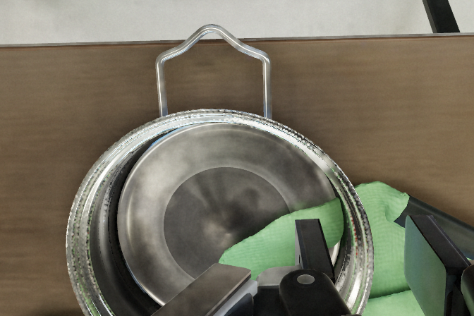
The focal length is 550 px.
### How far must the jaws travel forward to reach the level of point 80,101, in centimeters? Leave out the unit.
3.6

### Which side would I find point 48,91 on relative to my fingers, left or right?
left

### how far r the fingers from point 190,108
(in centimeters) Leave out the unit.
7.6

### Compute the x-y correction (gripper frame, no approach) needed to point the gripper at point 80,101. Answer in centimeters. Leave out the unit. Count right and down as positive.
[-9.5, -3.8]

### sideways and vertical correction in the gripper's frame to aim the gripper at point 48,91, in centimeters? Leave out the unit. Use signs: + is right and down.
[-10.6, -4.2]

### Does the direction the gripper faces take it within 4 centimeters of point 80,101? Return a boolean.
false

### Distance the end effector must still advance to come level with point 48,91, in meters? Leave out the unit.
0.036

